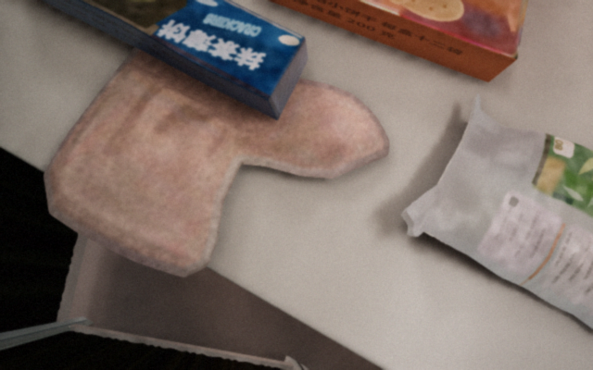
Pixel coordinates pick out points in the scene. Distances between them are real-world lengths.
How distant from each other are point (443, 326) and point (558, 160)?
0.14m

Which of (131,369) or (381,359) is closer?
(381,359)

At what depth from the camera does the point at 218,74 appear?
0.879 feet

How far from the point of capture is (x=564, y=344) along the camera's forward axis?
0.30 m

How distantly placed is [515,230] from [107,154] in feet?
0.89

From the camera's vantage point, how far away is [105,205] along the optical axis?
0.837 feet

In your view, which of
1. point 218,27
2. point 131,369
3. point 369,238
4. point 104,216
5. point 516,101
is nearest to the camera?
point 104,216

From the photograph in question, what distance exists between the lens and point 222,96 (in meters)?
0.30

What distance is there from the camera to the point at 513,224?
28.1cm

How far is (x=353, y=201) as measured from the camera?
11.93 inches

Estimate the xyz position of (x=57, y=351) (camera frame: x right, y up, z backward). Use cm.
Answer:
(-35.5, -24.8, -62.4)

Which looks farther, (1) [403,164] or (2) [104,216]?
(1) [403,164]

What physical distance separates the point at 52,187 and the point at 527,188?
307 millimetres

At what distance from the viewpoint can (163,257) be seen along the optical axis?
25.4 cm

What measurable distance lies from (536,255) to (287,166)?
0.583ft

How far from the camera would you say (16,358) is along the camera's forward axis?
54.9 centimetres

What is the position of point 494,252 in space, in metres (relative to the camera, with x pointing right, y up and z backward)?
(0.132, -0.046, -0.280)
